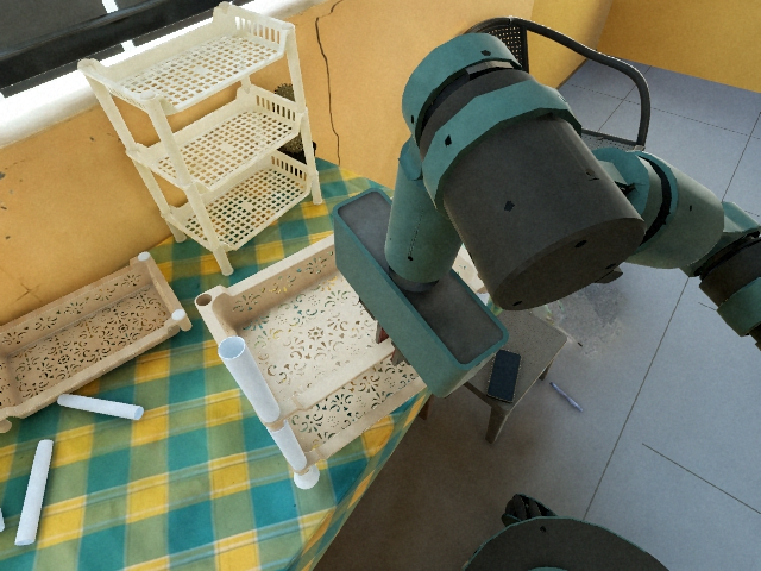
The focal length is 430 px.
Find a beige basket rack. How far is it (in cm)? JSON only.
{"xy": [327, 386], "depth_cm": 39.7}
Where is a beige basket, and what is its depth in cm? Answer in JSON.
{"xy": [25, 405], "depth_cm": 57.3}
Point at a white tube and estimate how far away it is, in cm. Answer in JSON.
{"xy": [243, 375], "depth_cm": 29.8}
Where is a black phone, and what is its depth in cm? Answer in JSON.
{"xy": [502, 365], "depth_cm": 109.0}
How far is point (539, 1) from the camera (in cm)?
167.9
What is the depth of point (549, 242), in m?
0.125
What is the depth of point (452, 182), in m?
0.155
